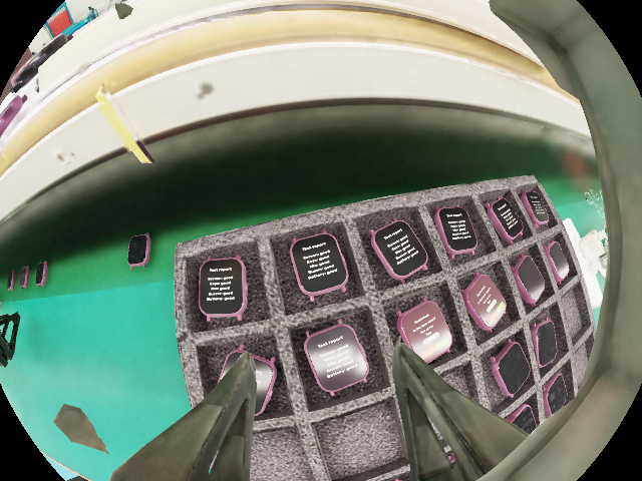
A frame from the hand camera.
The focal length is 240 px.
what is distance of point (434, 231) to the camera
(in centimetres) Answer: That's 19.1 cm.
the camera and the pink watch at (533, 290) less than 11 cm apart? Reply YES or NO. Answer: NO
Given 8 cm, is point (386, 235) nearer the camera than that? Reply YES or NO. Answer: NO
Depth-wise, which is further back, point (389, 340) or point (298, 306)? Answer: That's point (298, 306).
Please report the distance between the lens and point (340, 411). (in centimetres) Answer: Point (340, 411) sits about 13.5 cm away.
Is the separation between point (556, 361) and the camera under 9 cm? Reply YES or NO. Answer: NO
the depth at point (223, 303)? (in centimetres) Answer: Estimated at 16.1 cm.
